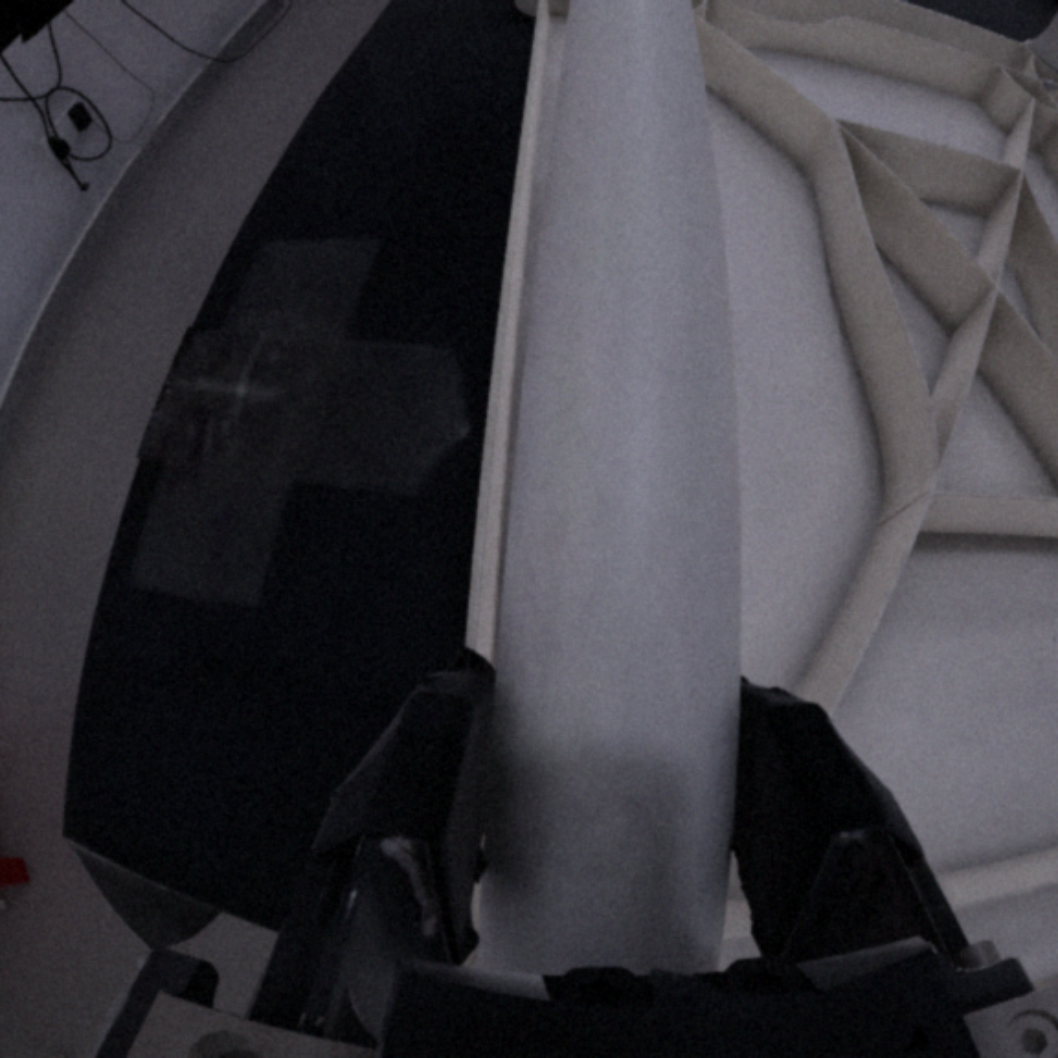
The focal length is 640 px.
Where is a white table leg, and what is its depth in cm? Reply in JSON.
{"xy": [627, 577], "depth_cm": 8.3}
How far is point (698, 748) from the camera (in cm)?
8.1
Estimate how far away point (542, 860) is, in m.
0.078
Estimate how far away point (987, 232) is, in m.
0.246
